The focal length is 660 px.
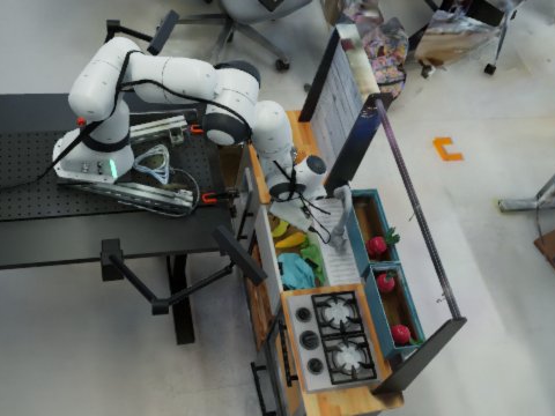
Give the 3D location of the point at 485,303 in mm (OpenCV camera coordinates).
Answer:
(887, 407, 2808)

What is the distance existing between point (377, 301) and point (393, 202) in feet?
3.856

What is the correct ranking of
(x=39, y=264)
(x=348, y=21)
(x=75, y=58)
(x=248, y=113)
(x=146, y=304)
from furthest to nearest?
1. (x=348, y=21)
2. (x=75, y=58)
3. (x=146, y=304)
4. (x=39, y=264)
5. (x=248, y=113)

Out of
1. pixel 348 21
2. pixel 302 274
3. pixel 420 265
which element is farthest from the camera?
pixel 348 21

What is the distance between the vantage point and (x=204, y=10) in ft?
11.477

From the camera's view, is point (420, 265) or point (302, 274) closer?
point (302, 274)

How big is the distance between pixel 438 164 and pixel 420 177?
14.0 cm

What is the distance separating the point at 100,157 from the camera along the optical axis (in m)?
1.832

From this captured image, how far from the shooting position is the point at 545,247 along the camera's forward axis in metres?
3.003

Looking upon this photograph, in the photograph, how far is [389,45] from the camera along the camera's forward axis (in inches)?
128.76

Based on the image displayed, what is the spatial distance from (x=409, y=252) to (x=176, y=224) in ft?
4.282

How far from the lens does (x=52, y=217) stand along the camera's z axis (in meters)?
1.860

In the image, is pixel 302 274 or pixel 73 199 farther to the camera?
pixel 302 274

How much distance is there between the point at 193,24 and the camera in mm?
3426

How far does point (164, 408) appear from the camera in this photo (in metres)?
2.329

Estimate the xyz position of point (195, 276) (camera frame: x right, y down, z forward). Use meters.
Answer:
(-0.323, 0.273, 2.633)

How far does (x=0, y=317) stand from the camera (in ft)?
7.890

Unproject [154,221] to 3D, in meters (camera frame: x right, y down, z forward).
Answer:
(-0.354, 0.038, 1.916)

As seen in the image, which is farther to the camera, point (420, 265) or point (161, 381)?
point (420, 265)

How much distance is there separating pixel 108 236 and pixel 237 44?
1816mm

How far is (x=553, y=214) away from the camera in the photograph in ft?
10.361

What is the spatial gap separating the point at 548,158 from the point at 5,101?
258.2 centimetres

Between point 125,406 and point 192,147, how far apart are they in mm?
946
